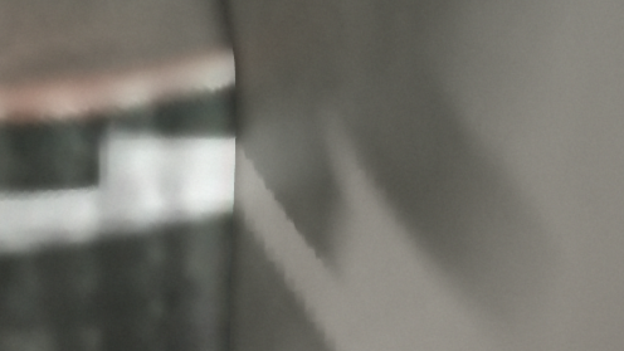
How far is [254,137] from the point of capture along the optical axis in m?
0.149

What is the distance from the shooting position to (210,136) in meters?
0.153

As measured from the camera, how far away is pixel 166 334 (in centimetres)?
17.0

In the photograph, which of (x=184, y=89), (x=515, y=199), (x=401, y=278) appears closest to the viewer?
(x=515, y=199)

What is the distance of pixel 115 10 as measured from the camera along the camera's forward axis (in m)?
0.142

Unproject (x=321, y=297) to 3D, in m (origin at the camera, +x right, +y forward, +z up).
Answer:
(0.001, 0.145, -0.015)

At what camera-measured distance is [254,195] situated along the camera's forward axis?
15.4cm

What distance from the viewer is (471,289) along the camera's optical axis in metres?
0.116

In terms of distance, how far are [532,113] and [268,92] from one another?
0.049 m

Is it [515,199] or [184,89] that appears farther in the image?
[184,89]

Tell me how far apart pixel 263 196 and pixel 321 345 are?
0.067 feet

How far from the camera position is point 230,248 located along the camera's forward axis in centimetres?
16.6

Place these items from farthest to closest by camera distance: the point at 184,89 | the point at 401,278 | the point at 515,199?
the point at 184,89 → the point at 401,278 → the point at 515,199

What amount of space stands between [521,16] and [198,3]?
0.058 metres

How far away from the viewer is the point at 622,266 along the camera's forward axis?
9.6cm

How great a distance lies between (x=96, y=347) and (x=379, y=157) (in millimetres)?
62

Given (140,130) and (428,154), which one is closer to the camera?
(428,154)

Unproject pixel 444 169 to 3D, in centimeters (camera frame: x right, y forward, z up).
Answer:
(1.3, 11.4, 0.1)

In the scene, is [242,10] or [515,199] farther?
[242,10]

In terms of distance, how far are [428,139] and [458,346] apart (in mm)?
22

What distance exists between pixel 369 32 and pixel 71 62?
0.042m

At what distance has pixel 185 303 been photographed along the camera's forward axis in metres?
0.169

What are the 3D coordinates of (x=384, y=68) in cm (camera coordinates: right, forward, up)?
(0.7, 11.8, 1.1)
